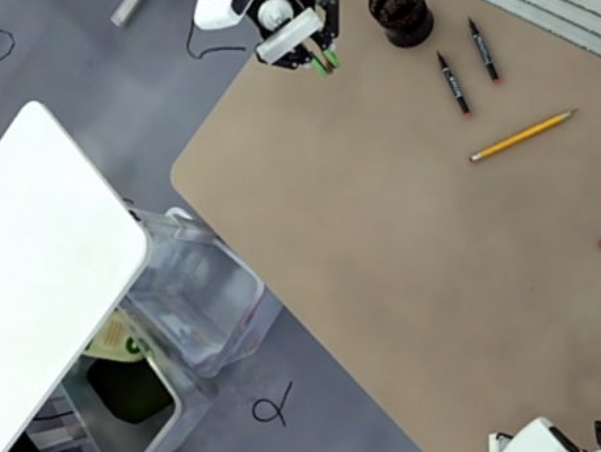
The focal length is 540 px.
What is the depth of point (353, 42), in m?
0.981
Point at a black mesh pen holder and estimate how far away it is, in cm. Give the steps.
Pixel: (421, 26)
Edge pixels: (378, 23), (425, 0)
Size in pixels = sqrt((425 - 378)^2 + (23 - 0)^2) = 52 px
Physical size: about 8.0 cm
Distance = focal length * physical size / size in pixels = 540 * 8.0 / 52 = 83.1 cm
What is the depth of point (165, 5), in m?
2.521
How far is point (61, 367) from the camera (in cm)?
113.3
